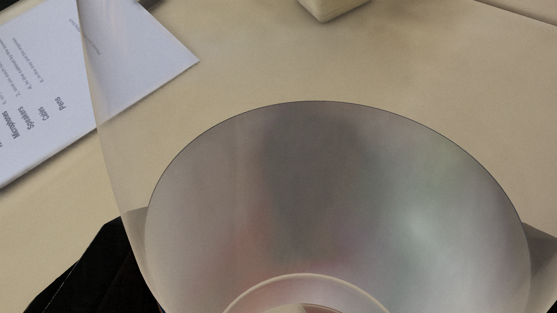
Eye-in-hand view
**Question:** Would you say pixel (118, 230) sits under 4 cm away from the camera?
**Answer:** no

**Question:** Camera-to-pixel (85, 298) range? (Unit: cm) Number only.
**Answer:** 6.1

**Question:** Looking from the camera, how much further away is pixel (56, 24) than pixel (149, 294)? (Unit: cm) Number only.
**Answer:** 34.1

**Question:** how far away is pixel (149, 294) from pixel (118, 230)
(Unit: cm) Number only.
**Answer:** 1.4

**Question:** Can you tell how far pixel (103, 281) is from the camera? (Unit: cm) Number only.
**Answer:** 6.4

